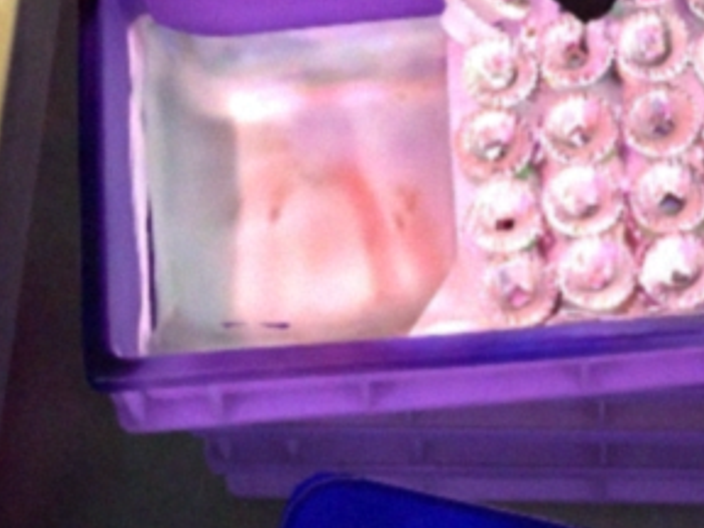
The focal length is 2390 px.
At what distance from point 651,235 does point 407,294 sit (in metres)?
0.202

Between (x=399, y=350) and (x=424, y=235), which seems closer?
(x=399, y=350)

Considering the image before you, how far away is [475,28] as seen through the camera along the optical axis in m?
1.890

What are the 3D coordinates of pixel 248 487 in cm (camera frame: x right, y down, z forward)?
(-9.9, 21.4, 229.1)

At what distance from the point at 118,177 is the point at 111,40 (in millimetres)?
114

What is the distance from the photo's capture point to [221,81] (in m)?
1.976

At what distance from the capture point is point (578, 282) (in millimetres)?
1795

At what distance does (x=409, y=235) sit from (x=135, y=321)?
23.0cm

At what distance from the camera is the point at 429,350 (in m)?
1.734

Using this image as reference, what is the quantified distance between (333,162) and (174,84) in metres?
0.146

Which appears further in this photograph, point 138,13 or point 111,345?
point 138,13

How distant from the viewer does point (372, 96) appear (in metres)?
1.955

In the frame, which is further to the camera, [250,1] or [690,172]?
[250,1]

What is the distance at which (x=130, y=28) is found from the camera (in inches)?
77.10

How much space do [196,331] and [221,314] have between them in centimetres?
3.2

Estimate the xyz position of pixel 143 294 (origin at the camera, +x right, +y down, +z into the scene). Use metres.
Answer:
(-0.165, 0.024, 1.890)

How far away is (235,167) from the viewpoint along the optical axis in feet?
6.385

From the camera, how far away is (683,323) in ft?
5.656

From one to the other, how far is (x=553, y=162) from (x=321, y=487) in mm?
311

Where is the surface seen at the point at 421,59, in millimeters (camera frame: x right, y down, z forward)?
(57, -168, 1963)

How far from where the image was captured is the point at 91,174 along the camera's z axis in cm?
181.9
